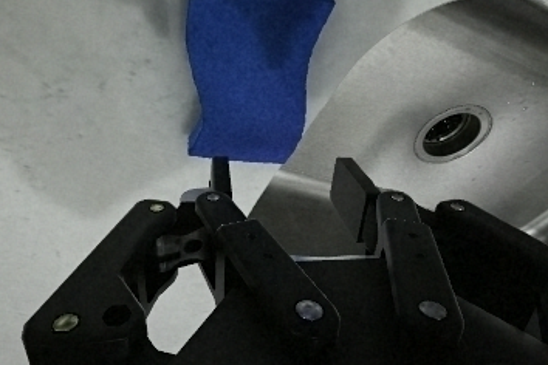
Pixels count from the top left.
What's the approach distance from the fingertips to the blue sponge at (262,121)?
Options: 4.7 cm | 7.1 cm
7.1 cm
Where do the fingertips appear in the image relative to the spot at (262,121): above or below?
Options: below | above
below
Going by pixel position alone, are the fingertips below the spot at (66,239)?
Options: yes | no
no
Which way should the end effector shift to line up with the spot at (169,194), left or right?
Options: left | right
left
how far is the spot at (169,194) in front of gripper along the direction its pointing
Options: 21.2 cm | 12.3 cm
12.3 cm
